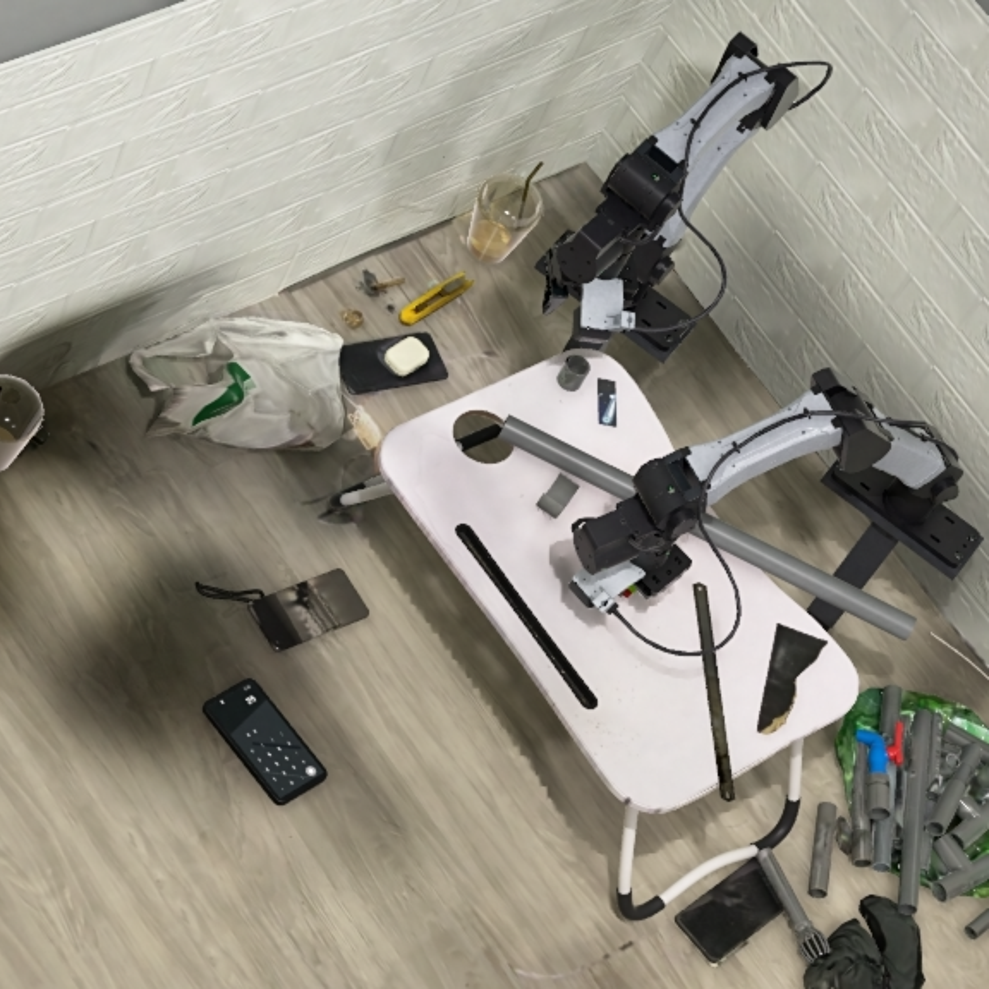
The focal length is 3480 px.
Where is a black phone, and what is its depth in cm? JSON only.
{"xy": [744, 891], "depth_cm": 438.1}
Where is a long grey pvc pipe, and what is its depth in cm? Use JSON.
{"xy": [859, 605], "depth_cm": 432.8}
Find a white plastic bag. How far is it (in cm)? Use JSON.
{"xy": [301, 397], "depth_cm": 453.4}
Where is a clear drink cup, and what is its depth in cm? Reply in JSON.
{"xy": [4, 430], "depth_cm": 431.9}
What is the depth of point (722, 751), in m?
4.184
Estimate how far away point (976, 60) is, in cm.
428.4
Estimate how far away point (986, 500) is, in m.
4.559
